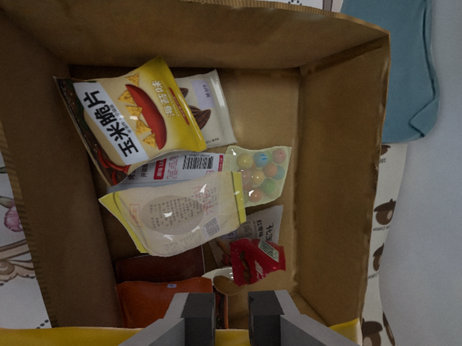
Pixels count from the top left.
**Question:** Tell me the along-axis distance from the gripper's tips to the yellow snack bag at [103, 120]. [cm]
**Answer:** Approx. 6.1 cm

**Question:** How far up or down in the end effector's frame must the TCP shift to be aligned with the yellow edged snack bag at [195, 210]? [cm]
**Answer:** 2.2 cm up

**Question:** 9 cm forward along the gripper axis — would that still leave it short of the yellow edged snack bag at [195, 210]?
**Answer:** Yep

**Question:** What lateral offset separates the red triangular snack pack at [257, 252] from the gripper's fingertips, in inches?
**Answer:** 1.2 in right

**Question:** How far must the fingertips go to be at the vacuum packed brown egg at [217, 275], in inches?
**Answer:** Approx. 7.4 in

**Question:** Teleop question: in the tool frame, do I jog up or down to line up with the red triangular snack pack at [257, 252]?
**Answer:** Down

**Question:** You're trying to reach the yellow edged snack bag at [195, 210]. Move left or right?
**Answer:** Left

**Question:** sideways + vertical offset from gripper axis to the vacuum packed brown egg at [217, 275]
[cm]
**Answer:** 1.3 cm left and 6.5 cm down

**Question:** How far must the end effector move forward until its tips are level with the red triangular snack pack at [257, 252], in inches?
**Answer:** Approx. 5.7 in

